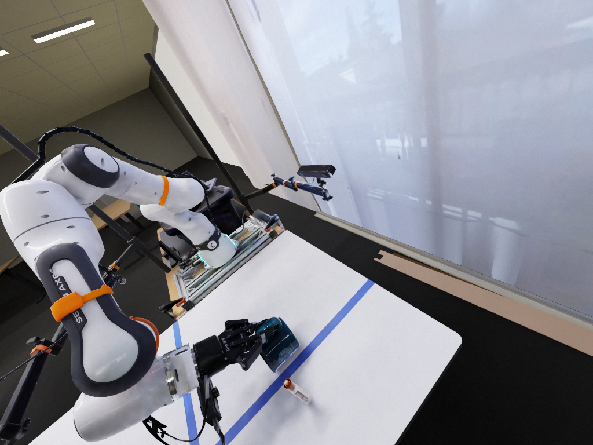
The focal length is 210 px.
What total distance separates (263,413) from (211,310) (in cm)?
43.7

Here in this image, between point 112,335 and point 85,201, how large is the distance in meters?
0.350

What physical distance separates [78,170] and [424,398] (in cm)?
84.7

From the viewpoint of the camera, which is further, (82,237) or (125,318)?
(82,237)

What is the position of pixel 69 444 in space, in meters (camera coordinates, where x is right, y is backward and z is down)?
(-0.703, -0.664, 0.685)

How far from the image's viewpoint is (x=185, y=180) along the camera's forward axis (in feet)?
2.540

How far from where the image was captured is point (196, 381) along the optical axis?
1.249ft

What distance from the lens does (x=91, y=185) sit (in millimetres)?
477

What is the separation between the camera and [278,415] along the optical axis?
1.655 ft

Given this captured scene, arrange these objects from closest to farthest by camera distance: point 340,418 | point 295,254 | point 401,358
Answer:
point 340,418 → point 401,358 → point 295,254

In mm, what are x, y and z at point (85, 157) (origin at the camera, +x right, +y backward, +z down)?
(-445, -453, -136)

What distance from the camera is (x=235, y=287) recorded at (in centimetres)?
89.6

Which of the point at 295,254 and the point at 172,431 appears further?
the point at 295,254

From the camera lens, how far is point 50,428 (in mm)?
737

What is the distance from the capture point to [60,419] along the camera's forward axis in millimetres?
749

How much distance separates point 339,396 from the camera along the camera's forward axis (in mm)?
486

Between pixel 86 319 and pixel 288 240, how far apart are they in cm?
72.6

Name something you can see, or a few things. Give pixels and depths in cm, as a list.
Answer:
- dark teal cup [280,353]: 54.0 cm
